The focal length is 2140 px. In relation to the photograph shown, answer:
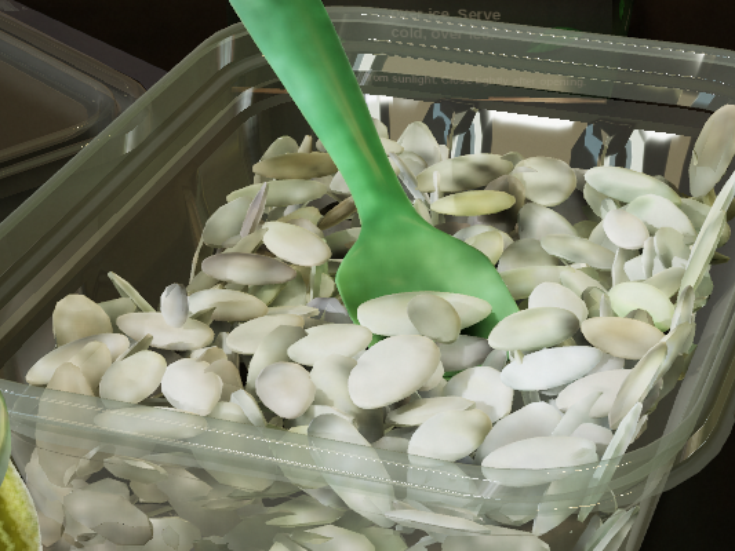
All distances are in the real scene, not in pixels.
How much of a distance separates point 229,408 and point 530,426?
5.3 centimetres

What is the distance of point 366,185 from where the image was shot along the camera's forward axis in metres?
0.44

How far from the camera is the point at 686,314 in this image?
392 millimetres

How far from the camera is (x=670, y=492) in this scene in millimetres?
437

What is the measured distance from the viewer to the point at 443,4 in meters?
0.60

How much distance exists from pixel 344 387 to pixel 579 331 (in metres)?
0.06

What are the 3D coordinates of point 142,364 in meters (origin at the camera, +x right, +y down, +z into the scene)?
(-0.040, 0.016, 0.382)

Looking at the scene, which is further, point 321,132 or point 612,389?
point 321,132

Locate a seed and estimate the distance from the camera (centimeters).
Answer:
(452, 441), 35.9 centimeters

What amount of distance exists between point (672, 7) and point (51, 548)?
0.35 metres

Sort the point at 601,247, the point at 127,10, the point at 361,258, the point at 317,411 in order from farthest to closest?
1. the point at 127,10
2. the point at 601,247
3. the point at 361,258
4. the point at 317,411

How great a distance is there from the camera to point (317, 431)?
35.7cm

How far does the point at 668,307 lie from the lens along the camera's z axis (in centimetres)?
41.1

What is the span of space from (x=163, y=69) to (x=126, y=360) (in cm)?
27.0

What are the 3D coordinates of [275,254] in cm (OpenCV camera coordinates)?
(-1.9, -0.4, 43.5)

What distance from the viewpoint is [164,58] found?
0.65m

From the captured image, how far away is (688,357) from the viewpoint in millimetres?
408

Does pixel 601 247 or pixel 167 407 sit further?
pixel 601 247
